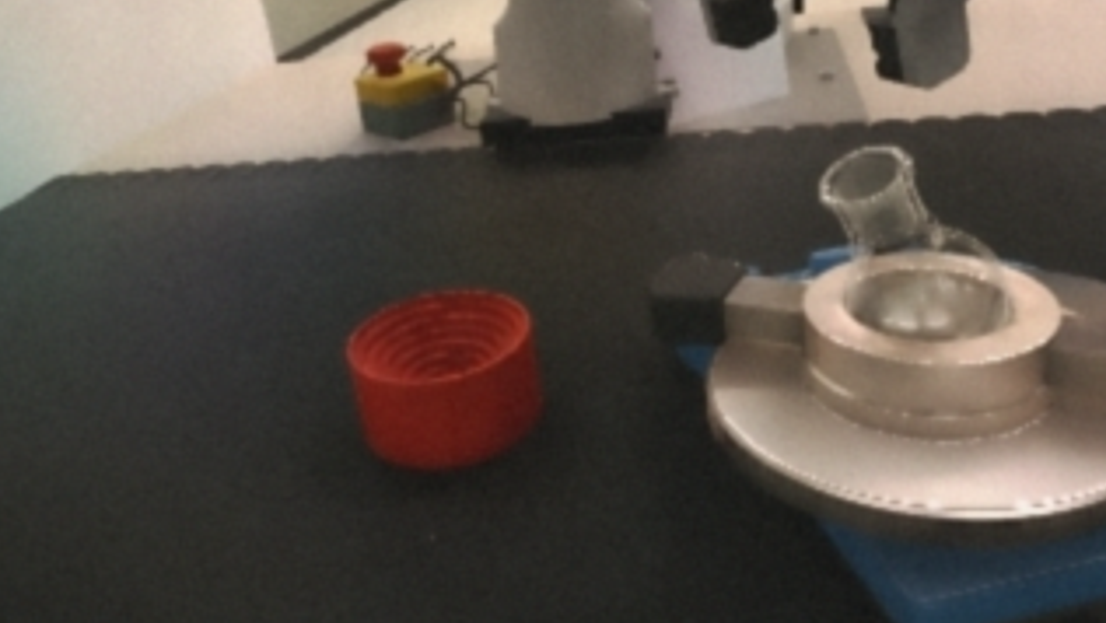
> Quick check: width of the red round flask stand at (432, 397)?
approx. 9.0 cm
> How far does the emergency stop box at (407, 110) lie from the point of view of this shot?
approx. 97.5 cm
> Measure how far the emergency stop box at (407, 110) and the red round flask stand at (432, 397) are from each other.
approx. 57.8 cm
